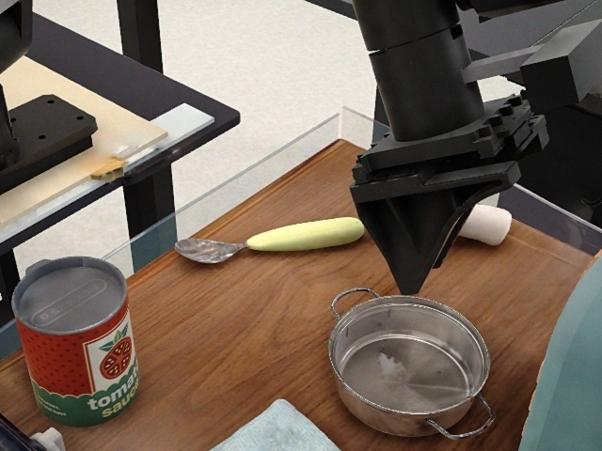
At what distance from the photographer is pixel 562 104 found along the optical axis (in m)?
0.450

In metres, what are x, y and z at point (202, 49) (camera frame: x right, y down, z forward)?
(-0.262, -0.470, 2.356)

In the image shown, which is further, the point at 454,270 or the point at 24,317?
the point at 454,270

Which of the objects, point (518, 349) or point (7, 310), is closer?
point (518, 349)

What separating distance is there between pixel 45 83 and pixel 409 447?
0.522 meters

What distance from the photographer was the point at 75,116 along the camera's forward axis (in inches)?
30.03

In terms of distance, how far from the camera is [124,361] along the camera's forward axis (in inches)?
20.78

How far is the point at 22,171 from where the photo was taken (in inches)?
28.33

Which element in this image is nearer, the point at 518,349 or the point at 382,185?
the point at 382,185

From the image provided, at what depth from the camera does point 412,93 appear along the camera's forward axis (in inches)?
19.94

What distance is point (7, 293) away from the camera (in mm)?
1320

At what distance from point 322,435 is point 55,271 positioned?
0.188 metres

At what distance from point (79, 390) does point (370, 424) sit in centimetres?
17.4

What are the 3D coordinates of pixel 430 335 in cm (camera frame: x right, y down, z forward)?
(8.7, 7.5, 59.8)

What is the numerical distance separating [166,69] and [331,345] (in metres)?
1.813

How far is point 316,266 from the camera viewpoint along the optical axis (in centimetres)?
66.0

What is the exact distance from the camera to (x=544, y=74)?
17.67 inches
